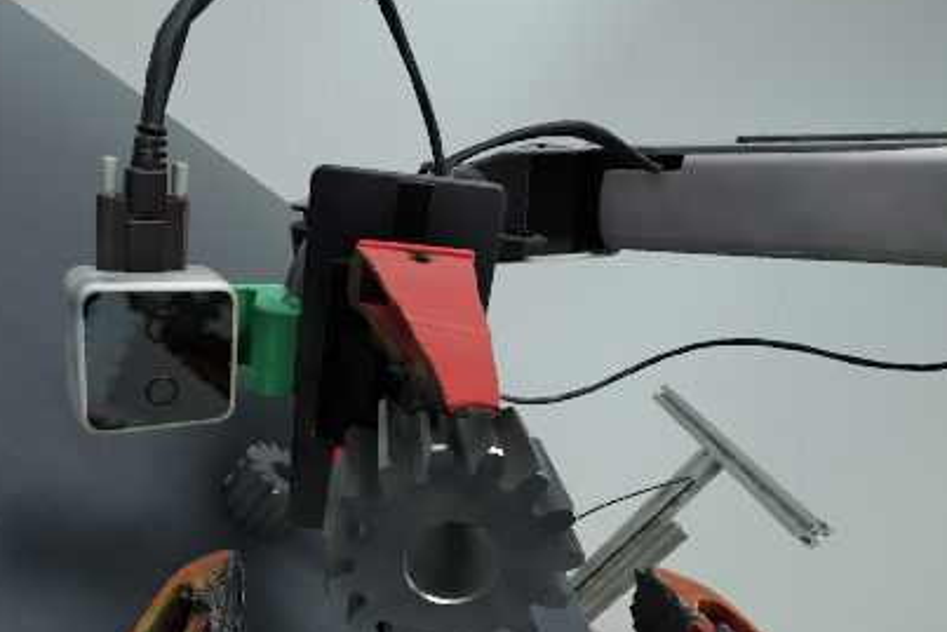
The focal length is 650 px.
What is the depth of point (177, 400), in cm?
18.0
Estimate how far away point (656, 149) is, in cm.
46.8
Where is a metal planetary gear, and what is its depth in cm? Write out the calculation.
Location: (452, 499)
Endpoints: (324, 524), (580, 543)
Apparent size = √((580 − 324)² + (543 − 524)²) = 257 px
True size ≈ 4.1 cm
Distance = focal length × true size ÷ apparent size = 650 × 4.1 ÷ 257 = 10.4 cm
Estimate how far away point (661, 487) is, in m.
1.191
